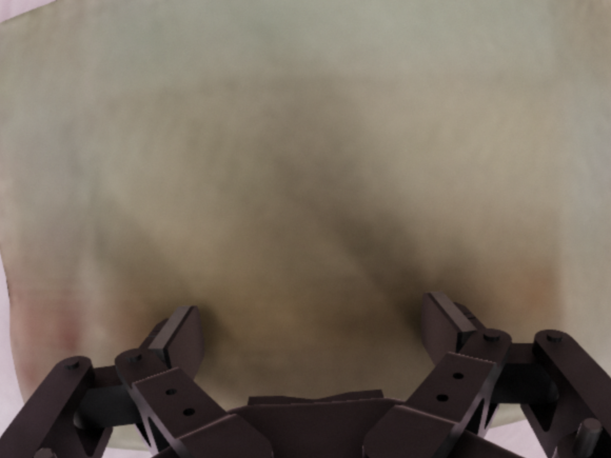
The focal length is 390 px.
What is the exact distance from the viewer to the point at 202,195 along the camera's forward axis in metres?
0.145

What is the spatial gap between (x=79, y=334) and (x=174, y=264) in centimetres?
5.6

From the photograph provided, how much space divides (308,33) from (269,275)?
9.3 centimetres

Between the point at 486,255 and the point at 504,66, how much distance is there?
0.254 ft

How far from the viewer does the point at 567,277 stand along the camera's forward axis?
14.8 cm

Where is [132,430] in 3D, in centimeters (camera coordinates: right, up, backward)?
(-7.6, -8.8, -14.5)

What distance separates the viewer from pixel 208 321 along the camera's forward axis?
0.149 m

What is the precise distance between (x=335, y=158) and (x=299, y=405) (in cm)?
9.1

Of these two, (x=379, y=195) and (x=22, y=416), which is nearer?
(x=22, y=416)

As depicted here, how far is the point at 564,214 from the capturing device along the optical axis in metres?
0.147

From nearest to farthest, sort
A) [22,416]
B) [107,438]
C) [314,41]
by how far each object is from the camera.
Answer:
1. [22,416]
2. [107,438]
3. [314,41]

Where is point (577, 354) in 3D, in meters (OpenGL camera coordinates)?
(0.072, -0.033, -0.083)

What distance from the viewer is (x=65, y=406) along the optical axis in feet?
0.248

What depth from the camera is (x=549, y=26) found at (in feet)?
0.431

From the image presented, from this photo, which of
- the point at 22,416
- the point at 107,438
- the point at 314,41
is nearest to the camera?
the point at 22,416

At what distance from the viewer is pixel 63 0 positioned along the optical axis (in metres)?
0.127

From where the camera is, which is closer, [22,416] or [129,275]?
[22,416]

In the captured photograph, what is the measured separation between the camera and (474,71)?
0.136 m

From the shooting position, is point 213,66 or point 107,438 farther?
point 213,66

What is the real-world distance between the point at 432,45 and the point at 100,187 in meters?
0.142

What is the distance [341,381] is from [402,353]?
26mm

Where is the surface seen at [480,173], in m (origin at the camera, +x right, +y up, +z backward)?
(0.069, 0.022, -0.144)

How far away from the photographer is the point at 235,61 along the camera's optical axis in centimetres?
13.5
